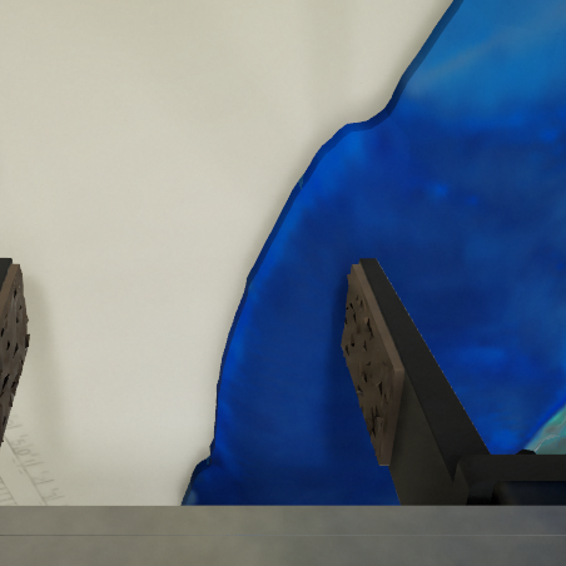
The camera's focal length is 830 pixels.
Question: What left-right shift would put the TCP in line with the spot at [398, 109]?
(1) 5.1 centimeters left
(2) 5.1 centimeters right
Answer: 2

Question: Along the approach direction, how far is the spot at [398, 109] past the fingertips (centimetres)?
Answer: 1.7 centimeters

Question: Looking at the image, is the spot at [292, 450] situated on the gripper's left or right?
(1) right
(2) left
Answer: 1

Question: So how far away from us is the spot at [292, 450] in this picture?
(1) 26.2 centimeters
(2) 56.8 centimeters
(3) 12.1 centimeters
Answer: 1

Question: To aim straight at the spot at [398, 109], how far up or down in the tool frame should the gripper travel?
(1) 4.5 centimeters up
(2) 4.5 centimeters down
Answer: 1

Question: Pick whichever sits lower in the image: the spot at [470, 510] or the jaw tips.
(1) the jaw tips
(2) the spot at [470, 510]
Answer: 2

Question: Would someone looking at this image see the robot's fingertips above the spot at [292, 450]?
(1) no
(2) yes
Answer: 2

